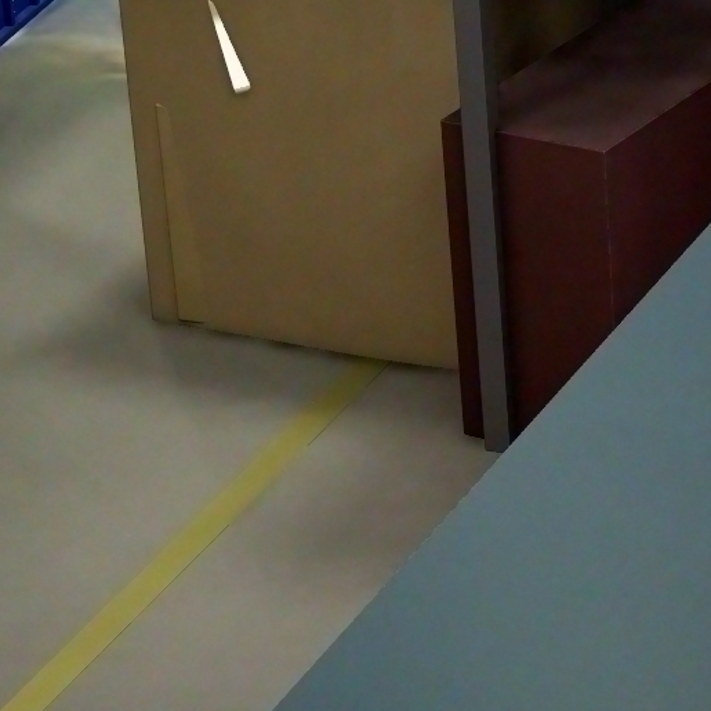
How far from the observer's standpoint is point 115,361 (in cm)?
434.8

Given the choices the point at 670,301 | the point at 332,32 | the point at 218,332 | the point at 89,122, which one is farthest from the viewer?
the point at 89,122

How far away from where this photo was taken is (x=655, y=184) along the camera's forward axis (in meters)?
3.94

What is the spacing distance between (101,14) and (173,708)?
191.9 centimetres

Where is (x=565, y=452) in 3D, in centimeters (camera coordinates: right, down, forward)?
(13.5, 6.2, 249.7)

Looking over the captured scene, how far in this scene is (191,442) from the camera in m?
4.15

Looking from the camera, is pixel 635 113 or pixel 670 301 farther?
pixel 635 113

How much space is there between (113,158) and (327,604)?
4.033 feet

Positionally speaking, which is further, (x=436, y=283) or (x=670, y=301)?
(x=436, y=283)

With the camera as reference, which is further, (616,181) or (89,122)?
(89,122)

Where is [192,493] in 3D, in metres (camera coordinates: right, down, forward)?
(-0.170, 0.144, 4.039)

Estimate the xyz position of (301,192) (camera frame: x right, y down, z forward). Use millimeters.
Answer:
(-59, -179, 4240)

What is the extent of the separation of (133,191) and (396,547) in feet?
3.37

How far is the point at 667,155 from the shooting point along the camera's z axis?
395.2 cm

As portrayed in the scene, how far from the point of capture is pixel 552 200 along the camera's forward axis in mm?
3911

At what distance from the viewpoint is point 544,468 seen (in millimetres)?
2478

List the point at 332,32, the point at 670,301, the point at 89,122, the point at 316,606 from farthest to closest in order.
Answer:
1. the point at 89,122
2. the point at 332,32
3. the point at 316,606
4. the point at 670,301

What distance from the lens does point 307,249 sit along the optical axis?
4.27 metres

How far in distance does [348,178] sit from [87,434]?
0.40 meters

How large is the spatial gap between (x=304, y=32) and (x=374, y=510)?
538 millimetres

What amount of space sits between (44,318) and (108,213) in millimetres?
301

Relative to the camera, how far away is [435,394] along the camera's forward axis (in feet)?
13.80

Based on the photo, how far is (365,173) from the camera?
4.19m
